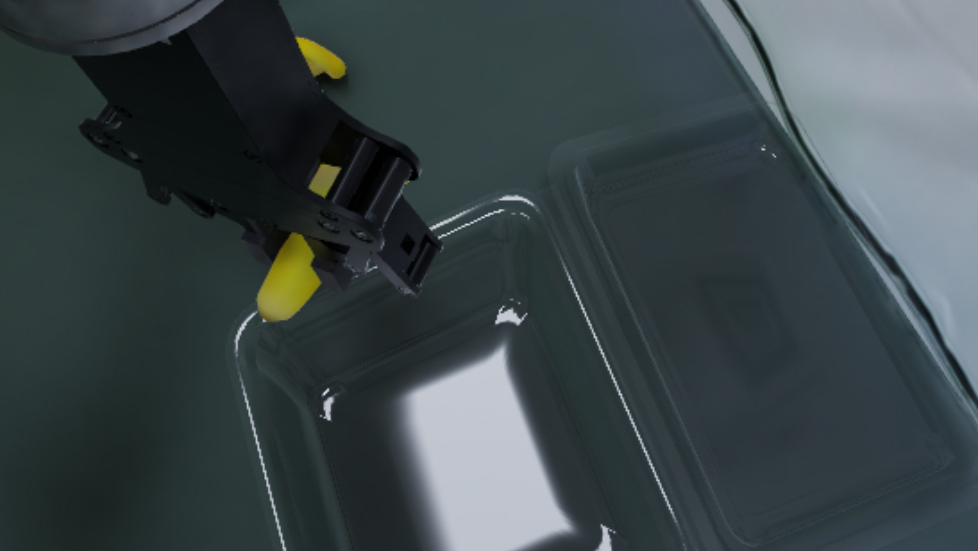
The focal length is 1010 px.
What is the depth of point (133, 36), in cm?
18.1
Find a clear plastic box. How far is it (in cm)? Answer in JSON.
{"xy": [463, 471], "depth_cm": 37.2}
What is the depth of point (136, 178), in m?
0.443
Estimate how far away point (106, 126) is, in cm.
26.3
